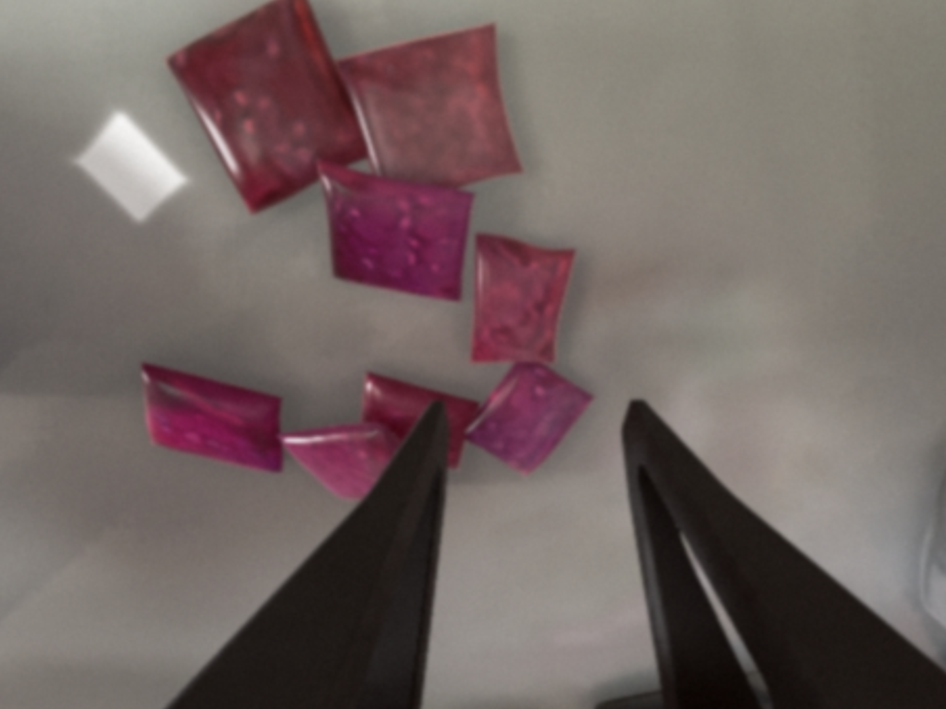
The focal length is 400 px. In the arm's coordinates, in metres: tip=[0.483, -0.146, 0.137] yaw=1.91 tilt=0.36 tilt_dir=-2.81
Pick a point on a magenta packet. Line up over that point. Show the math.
Magenta packet: pixel (407, 235)
Going straight down, the gripper lands at: (528, 345)
Offset right in the picture ≈ -0.038 m
Offset up in the picture ≈ 0.040 m
Picture right, in the arm's axes = (cos(yaw), sin(yaw)) = (cos(1.91), sin(1.91)) = (-0.333, 0.943)
Picture up, in the arm's axes = (-sin(yaw), cos(yaw)) = (-0.943, -0.333)
Move = offset right × picture right + offset up × picture up = -0.038 × (-0.333, 0.943) + 0.040 × (-0.943, -0.333) = (-0.025, -0.049) m
New position = tip + move = (0.483, -0.146) + (-0.025, -0.049) = (0.458, -0.195) m
Distance to move = √((-0.025)² + (-0.049)²) = 0.055 m
Lined up already (within 0.02 m)? 0.055 ≥ 0.02, so no
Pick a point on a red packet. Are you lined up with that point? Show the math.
Red packet: pixel (503, 291)
Going straight down, the gripper lands at: (528, 345)
Offset right in the picture ≈ -0.009 m
Offset up in the picture ≈ 0.020 m
Picture right, in the arm's axes = (cos(yaw), sin(yaw)) = (cos(1.91), sin(1.91)) = (-0.333, 0.943)
Picture up, in the arm's axes = (-sin(yaw), cos(yaw)) = (-0.943, -0.333)
Move = offset right × picture right + offset up × picture up = -0.009 × (-0.333, 0.943) + 0.020 × (-0.943, -0.333) = (-0.016, -0.015) m
New position = tip + move = (0.483, -0.146) + (-0.016, -0.015) = (0.467, -0.161) m
Distance to move = √((-0.016)² + (-0.015)²) = 0.022 m
Lined up (within 0.02 m)? 0.022 ≥ 0.02, so no
